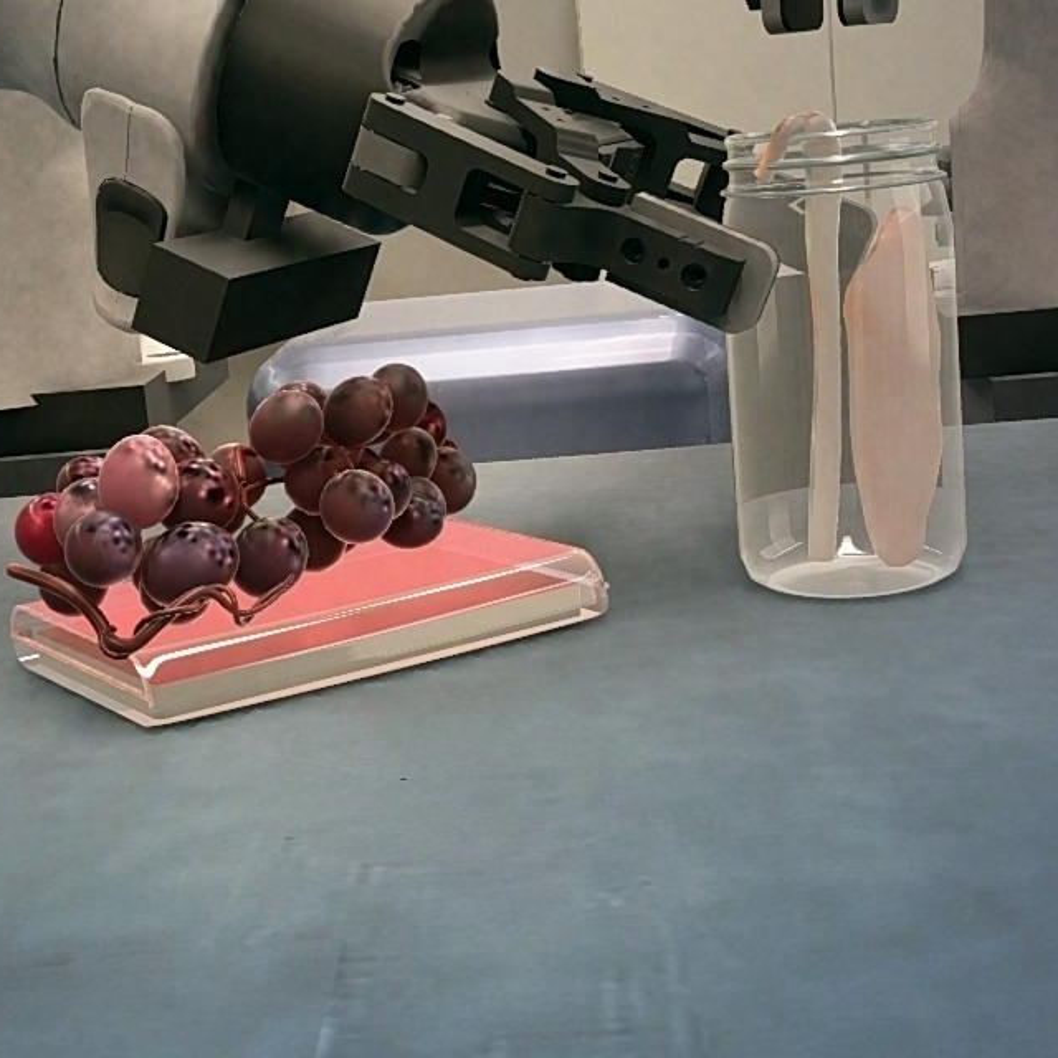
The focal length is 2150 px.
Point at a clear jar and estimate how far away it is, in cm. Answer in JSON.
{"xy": [873, 227], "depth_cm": 51.0}
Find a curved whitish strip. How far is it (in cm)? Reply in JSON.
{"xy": [779, 146], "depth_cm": 51.2}
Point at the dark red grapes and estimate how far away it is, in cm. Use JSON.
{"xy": [200, 549], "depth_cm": 48.6}
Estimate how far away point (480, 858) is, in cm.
38.3
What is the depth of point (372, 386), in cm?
52.8
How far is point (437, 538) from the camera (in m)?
0.55
